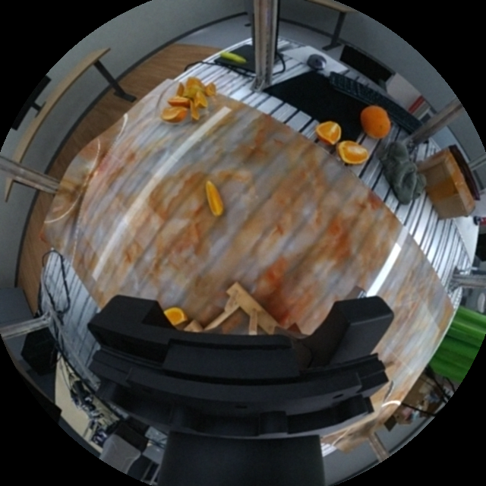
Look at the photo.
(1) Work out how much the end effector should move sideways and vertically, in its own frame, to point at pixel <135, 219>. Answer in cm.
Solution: The alignment correction needed for pixel <135, 219> in the gripper's frame is 23.8 cm to the left and 4.8 cm up.
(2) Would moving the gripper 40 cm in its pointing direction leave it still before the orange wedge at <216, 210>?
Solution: no
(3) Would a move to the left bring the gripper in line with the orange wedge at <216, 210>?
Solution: yes
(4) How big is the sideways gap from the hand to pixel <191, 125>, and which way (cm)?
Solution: 13.1 cm to the left to line up with pixel <191, 125>.
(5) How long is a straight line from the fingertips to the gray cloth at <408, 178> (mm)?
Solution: Around 445 mm, I'd say.
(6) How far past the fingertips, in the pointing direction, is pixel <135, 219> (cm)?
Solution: Close to 20.6 cm.
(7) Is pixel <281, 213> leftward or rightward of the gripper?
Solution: Should be right.
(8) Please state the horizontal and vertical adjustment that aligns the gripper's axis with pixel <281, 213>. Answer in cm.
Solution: The in-plane displacement from the gripper axis to pixel <281, 213> amounts to 5.6 cm to the right and 5.9 cm up.
